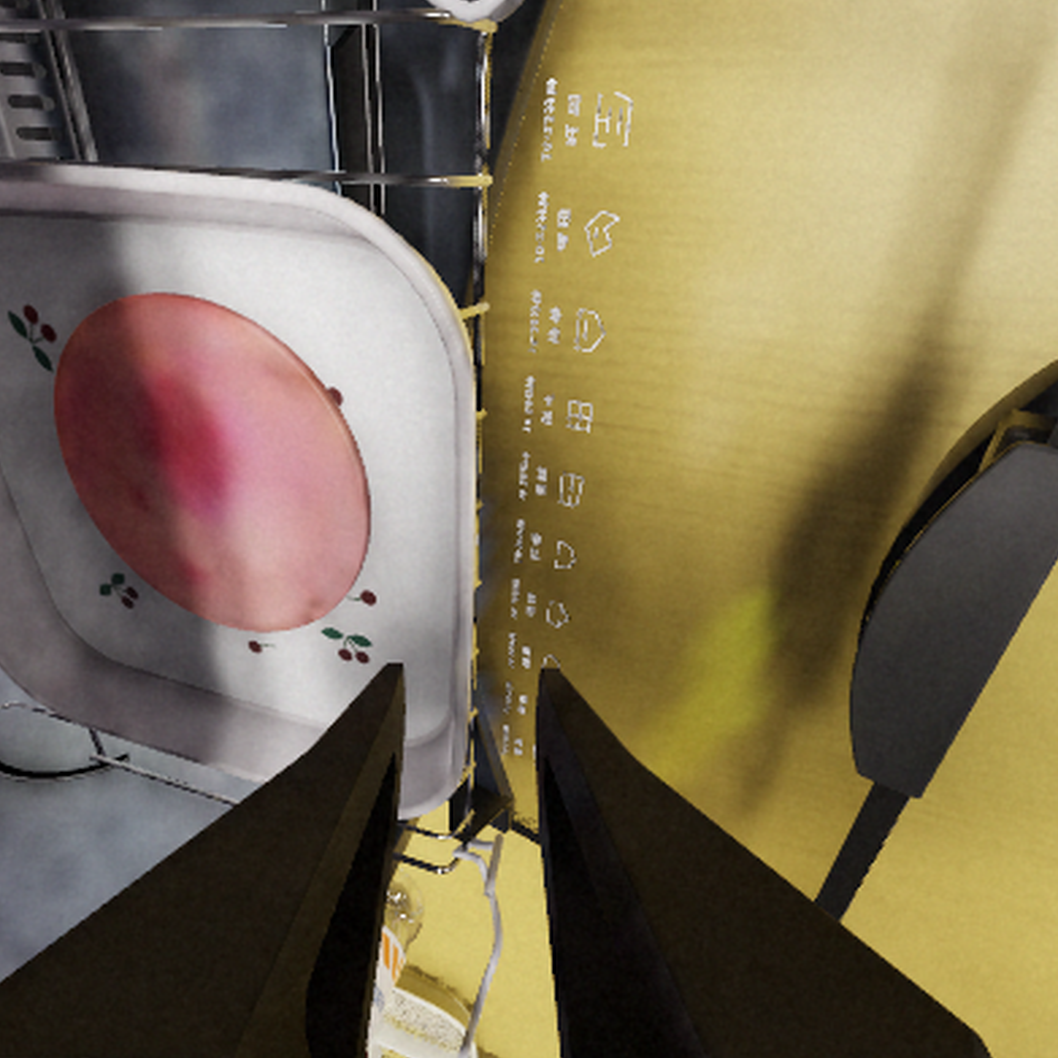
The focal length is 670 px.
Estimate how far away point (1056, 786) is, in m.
0.21
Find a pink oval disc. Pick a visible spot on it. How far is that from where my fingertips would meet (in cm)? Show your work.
Where the fingertips would meet: pixel (470, 695), depth ≈ 11.7 cm
Pink oval disc: pixel (198, 399), depth ≈ 14.3 cm
Forward = object depth − fingertip depth = 14.3 − 11.7 = 2.6 cm
Right of the fingertips ≈ -5.8 cm
Down from the fingertips ≈ -5.8 cm
Straight-line distance = √(forward² + right² + down²) = √(2.6² + (-5.8)² + (-5.8)²) = 8.6 cm
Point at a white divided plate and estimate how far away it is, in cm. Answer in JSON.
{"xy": [415, 1051], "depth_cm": 43.7}
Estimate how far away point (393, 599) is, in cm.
15.8
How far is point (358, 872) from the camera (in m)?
0.10
